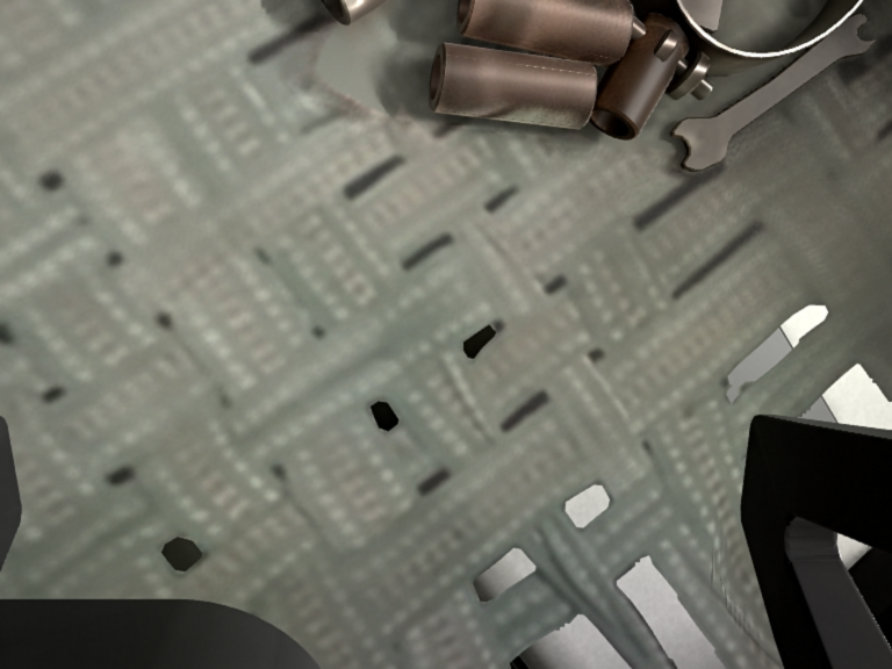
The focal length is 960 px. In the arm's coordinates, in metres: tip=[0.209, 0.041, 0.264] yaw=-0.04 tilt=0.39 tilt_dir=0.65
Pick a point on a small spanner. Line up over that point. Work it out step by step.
Small spanner: pixel (713, 143)
Where the gripper would land: (214, 302)
Gap right in the image: about 0.215 m
Gap up in the image: about 0.066 m
Image right, in the arm's axes = (cos(yaw), sin(yaw)) = (cos(-0.04), sin(-0.04)) = (0.999, -0.040)
Image up, in the arm's axes = (-sin(yaw), cos(yaw)) = (0.040, 0.999)
Move = gap right * image right + gap up * image up = 0.215 * (0.999, -0.040) + 0.066 * (0.040, 0.999) = (0.217, 0.057) m
Goal = tip + move = (0.209, 0.041) + (0.217, 0.057) = (0.426, 0.098) m
Length of the move = sqrt(0.217^2 + 0.057^2) = 0.224 m
Already lined up (within 0.02 m)? 0.224 >= 0.02, so no
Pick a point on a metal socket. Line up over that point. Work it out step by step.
Metal socket: pixel (506, 81)
Where the gripper would land: (214, 302)
Gap right in the image: about 0.113 m
Gap up in the image: about 0.086 m
Image right, in the arm's axes = (cos(yaw), sin(yaw)) = (cos(-0.04), sin(-0.04)) = (0.999, -0.040)
Image up, in the arm's axes = (-sin(yaw), cos(yaw)) = (0.040, 0.999)
Move = gap right * image right + gap up * image up = 0.113 * (0.999, -0.040) + 0.086 * (0.040, 0.999) = (0.116, 0.081) m
Goal = tip + move = (0.209, 0.041) + (0.116, 0.081) = (0.325, 0.122) m
Length of the move = sqrt(0.116^2 + 0.081^2) = 0.141 m
Already lined up (within 0.02 m)? 0.141 >= 0.02, so no
